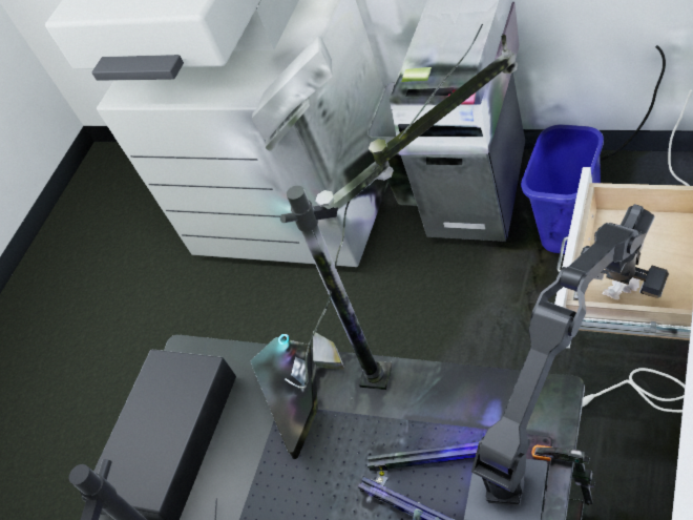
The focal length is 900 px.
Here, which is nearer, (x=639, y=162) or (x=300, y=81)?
(x=300, y=81)

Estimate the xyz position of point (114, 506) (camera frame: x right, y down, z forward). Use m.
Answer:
(-0.364, 0.388, 1.416)

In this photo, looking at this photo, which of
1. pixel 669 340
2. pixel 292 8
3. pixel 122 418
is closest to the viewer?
pixel 122 418

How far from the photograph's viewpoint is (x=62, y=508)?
296.9 centimetres

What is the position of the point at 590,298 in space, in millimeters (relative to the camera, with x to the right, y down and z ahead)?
(565, 90, 2079)

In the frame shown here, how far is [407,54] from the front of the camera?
2.718 metres

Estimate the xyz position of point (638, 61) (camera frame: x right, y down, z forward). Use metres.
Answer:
(0.951, -0.645, 2.926)

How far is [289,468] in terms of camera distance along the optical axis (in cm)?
191.5

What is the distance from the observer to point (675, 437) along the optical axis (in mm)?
2535

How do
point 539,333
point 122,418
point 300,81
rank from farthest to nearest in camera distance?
point 300,81, point 122,418, point 539,333

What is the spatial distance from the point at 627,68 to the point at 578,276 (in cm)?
155.6

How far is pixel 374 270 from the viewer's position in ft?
10.600

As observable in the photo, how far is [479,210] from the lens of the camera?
2.986 m

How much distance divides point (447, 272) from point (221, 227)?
2.722 feet

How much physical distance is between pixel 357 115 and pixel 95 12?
0.930m

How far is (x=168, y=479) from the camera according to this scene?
1891 millimetres

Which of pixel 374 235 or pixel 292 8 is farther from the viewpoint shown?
pixel 374 235

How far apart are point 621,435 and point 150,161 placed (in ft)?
5.711

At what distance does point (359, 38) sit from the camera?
10.094ft

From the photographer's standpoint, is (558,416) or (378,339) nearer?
(558,416)

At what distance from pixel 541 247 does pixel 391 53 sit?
87.1cm

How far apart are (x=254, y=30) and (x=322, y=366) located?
4.021 ft

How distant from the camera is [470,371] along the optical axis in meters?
1.953
